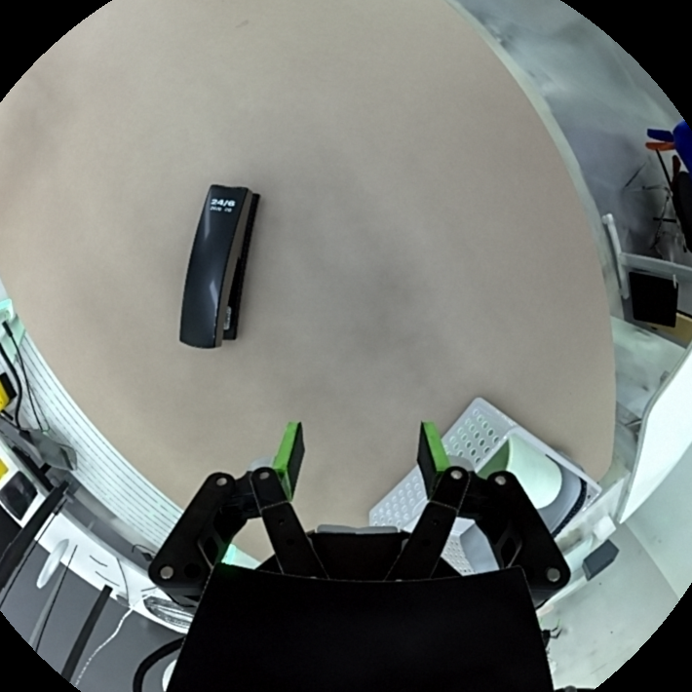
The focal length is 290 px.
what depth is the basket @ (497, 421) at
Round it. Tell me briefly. That's 22 centimeters.
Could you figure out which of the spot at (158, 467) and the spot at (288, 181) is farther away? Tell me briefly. The spot at (158, 467), it's more distant.
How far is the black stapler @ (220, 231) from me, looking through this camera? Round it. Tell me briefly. Depth: 16 centimeters.
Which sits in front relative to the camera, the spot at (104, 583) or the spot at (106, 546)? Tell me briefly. Going with the spot at (106, 546).
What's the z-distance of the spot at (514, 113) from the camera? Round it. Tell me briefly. It's about 18 centimeters away.
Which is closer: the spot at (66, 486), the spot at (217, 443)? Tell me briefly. The spot at (217, 443), I think.
